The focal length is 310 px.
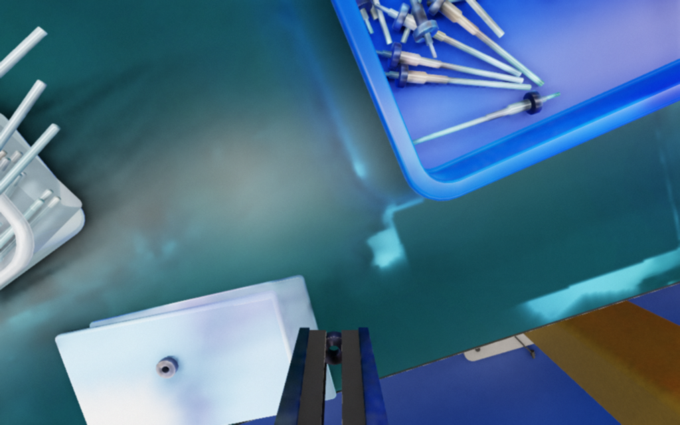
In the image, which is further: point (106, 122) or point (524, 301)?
point (524, 301)

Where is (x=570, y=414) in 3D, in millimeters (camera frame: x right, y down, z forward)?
(815, 716, 1114)

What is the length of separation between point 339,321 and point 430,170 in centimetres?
12.8

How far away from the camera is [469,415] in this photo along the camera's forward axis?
3.644 ft

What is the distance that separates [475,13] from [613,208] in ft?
0.545

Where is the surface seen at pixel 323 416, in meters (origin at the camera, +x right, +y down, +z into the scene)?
(-0.007, 0.079, 0.121)

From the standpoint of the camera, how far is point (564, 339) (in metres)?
0.679

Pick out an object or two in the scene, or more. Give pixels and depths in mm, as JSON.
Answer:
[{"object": "pins", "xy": [14, 172], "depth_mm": 151}]

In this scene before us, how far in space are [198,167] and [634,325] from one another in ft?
2.639

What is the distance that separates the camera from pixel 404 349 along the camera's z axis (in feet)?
0.786

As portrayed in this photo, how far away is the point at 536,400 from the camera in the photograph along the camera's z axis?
1103 mm

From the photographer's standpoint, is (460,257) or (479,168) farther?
(460,257)

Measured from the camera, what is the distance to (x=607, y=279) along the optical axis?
0.232m

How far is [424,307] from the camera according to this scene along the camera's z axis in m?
0.234

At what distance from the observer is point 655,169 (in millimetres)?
219

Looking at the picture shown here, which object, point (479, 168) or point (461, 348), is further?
point (461, 348)

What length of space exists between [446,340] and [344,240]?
0.363 ft

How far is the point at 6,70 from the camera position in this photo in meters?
0.144
